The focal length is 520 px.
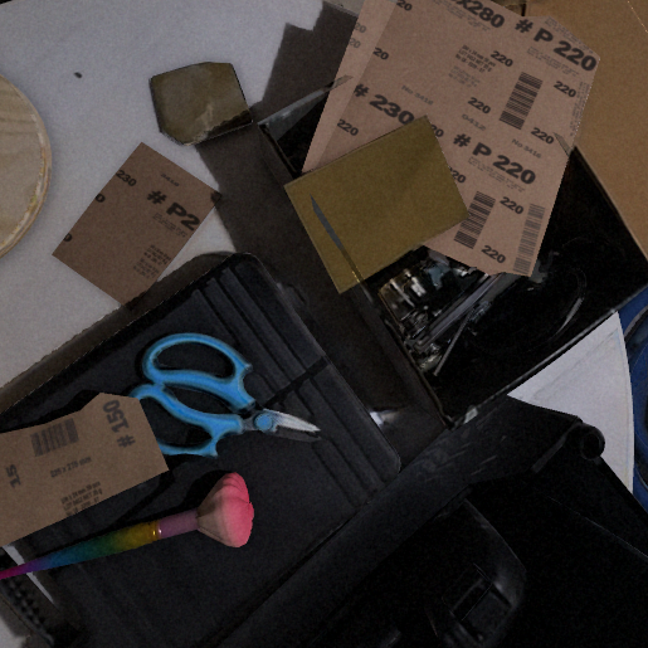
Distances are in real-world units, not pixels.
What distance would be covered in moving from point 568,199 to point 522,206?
0.068 meters

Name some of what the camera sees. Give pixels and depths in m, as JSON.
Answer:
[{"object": "gold sandpaper square", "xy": [414, 191], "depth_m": 0.400}, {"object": "brown sandpaper sheets", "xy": [414, 69], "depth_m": 0.387}]

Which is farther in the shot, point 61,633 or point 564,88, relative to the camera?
point 61,633

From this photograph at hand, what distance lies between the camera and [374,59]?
0.383m

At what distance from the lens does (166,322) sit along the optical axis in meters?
0.421

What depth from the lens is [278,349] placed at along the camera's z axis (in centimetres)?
42.9

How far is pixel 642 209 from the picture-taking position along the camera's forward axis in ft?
1.392

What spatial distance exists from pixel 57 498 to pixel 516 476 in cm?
32.4

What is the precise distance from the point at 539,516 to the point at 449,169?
0.918 feet

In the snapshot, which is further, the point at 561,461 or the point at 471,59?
the point at 561,461

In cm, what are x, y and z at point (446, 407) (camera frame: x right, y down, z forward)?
(10.4, 6.0, 44.1)

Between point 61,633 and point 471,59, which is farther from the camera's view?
point 61,633

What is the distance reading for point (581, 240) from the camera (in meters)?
0.446

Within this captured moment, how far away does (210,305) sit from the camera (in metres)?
0.423

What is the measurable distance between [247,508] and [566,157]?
1.222ft

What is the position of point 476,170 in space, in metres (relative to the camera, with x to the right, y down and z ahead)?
(0.128, -0.131, 0.403)

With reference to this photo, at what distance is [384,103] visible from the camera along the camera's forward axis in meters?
0.390

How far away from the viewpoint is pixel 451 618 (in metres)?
0.342
